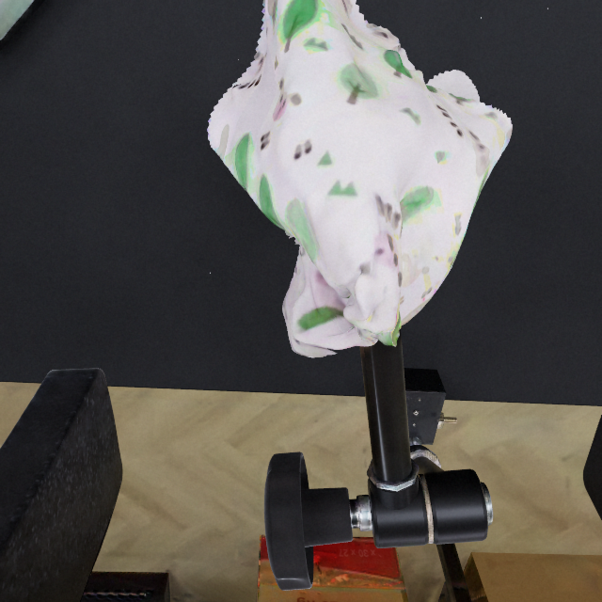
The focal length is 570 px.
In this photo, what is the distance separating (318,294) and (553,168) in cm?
32.0

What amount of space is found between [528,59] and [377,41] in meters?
0.255

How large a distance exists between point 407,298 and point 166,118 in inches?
11.11

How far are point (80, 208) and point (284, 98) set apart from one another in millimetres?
332

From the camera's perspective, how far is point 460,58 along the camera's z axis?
403mm

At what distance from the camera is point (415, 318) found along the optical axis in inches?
20.08

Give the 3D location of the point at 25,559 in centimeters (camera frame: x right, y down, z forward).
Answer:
(-2.8, 2.6, 5.7)

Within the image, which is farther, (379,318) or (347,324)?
(347,324)

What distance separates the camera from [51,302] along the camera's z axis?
0.493 meters

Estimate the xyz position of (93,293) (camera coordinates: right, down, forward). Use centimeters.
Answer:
(-17.9, -0.6, 49.0)

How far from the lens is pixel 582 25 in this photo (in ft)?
1.295

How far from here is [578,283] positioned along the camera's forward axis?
1.628 feet

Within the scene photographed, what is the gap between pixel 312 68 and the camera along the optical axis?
0.166 meters

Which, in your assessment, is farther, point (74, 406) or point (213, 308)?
point (213, 308)

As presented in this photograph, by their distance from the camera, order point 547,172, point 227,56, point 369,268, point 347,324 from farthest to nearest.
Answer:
1. point 547,172
2. point 227,56
3. point 347,324
4. point 369,268

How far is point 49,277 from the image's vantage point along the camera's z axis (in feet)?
1.577

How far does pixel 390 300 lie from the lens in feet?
0.506
